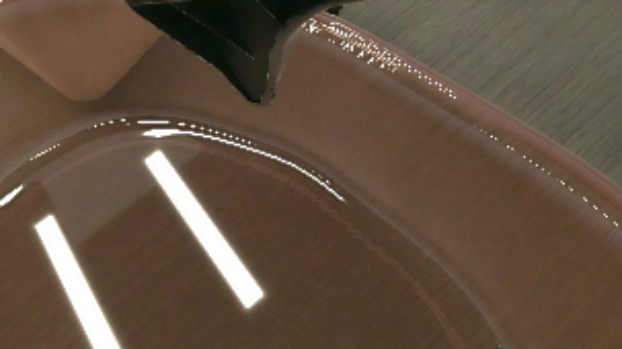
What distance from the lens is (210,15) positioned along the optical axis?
0.14 meters

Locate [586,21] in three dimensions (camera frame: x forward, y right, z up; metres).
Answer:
(0.319, 0.181, 0.110)

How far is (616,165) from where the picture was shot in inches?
11.24

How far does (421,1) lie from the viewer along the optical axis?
12.81 inches

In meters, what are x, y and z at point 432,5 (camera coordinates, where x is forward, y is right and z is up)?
(0.324, 0.084, 0.130)

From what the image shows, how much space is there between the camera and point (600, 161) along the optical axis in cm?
28.6

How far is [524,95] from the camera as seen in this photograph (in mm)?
300

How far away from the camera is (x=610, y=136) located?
29.1 centimetres

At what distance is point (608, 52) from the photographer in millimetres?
311

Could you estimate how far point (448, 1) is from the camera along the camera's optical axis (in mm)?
325

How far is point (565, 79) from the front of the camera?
30.4cm
